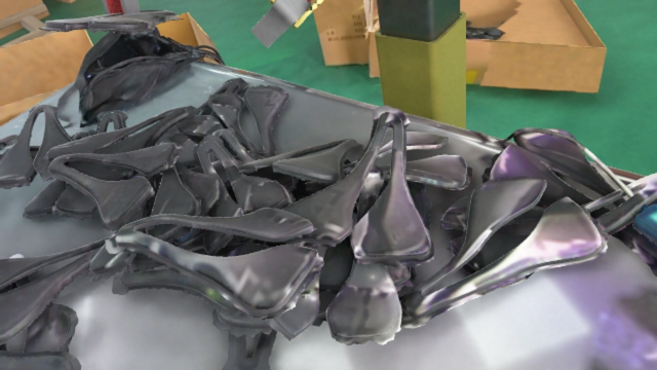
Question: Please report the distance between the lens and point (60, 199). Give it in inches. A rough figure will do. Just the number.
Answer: 30

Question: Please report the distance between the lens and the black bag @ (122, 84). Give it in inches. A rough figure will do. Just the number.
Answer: 40

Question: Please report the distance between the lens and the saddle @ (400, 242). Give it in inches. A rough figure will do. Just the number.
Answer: 22

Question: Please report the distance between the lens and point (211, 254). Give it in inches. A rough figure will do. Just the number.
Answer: 23

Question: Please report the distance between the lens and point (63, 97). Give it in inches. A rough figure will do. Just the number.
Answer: 44

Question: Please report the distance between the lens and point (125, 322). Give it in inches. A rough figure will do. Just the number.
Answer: 24

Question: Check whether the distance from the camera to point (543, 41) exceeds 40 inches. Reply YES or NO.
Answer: YES.

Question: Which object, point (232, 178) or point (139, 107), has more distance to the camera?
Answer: point (139, 107)

